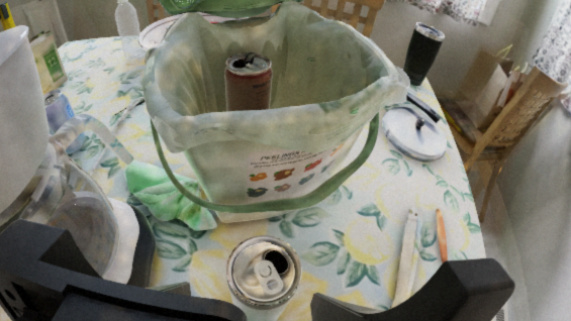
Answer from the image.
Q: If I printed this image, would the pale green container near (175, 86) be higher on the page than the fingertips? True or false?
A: True.
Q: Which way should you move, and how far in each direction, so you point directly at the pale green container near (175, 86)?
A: Go 8.4 centimetres to the left and 9.9 centimetres up.
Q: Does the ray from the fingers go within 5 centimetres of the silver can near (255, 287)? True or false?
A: True.
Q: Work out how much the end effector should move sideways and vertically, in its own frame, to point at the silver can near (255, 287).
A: The alignment correction needed for the silver can near (255, 287) in the gripper's own frame is 0.1 centimetres to the right and 2.4 centimetres down.
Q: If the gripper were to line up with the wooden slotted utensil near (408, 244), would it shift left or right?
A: Going by the photo, right.
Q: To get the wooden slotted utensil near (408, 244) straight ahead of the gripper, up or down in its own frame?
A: To aim directly at the wooden slotted utensil near (408, 244), the end effector must shift, in its own frame, down.
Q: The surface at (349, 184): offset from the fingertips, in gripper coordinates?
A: Using the gripper's own axes, the move from the fingertips to the surface at (349, 184) is 14.3 centimetres to the right, 7.3 centimetres down and 29.0 centimetres forward.
